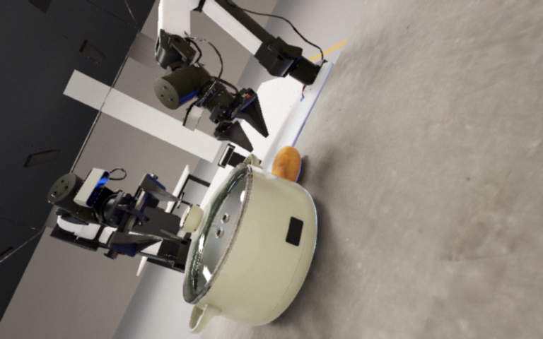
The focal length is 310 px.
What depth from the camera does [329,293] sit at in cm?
39.5

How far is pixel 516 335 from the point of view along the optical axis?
20.6cm

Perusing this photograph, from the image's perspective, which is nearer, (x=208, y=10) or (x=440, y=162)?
(x=440, y=162)

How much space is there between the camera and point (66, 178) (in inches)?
21.82

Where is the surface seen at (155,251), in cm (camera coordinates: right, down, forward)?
(-30.2, 21.2, 79.8)

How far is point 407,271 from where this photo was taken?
0.305 meters

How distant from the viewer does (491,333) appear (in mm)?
220

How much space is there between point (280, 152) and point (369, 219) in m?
0.294

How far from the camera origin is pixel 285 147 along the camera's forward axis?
646 mm

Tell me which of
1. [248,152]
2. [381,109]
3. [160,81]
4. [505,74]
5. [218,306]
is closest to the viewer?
[505,74]

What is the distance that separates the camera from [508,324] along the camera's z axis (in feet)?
0.699

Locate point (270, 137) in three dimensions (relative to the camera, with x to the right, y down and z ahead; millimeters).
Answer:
(-3, -100, 950)

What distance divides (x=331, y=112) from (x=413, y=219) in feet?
1.173

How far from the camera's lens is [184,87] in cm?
56.5

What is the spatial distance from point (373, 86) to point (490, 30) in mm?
196

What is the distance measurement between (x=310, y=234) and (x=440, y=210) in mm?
185

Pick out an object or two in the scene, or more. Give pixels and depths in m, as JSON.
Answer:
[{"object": "green electric pot", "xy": [252, 282], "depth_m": 0.408}, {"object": "clear glass lid", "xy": [211, 239], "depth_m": 0.430}]

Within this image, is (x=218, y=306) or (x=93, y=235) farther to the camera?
(x=93, y=235)
